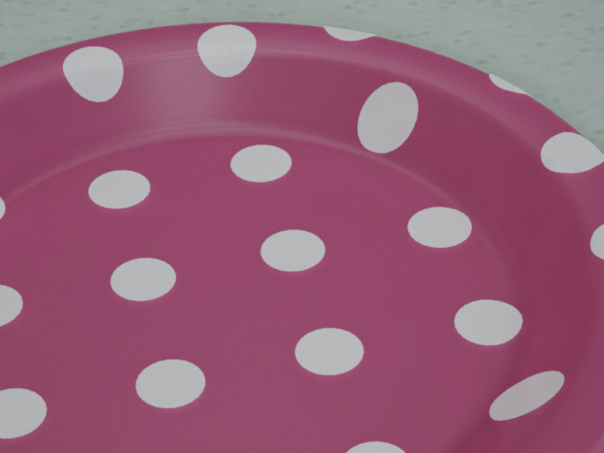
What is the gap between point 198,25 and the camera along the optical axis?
22.23 inches

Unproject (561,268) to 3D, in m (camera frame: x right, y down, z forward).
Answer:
(0.066, 0.011, 0.487)

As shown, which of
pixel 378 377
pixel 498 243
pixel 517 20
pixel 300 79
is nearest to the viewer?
pixel 378 377

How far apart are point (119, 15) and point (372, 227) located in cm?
13.5

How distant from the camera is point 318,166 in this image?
21.15 inches

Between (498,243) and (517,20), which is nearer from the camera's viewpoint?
(498,243)

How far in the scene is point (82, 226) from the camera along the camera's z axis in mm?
520

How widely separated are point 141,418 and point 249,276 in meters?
0.06

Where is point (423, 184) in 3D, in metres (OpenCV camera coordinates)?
(0.033, -0.012, 0.529)

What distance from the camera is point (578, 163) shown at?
0.51 m

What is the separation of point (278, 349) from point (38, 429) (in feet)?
0.21

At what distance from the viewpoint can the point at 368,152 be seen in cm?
54.1

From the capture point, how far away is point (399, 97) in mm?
542

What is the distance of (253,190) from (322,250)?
0.108 ft

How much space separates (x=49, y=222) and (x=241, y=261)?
0.06m

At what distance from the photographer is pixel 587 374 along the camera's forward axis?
448mm

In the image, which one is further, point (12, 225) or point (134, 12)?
point (134, 12)

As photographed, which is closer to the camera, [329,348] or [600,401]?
[600,401]

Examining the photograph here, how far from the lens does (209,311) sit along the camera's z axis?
0.49 metres

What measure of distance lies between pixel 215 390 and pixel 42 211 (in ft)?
0.28

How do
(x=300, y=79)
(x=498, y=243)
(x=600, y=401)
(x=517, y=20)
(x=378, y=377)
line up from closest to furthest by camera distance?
(x=600, y=401) < (x=378, y=377) < (x=498, y=243) < (x=300, y=79) < (x=517, y=20)

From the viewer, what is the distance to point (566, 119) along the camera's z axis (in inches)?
21.84

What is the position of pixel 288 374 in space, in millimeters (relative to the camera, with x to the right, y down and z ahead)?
(-3, 37, 473)
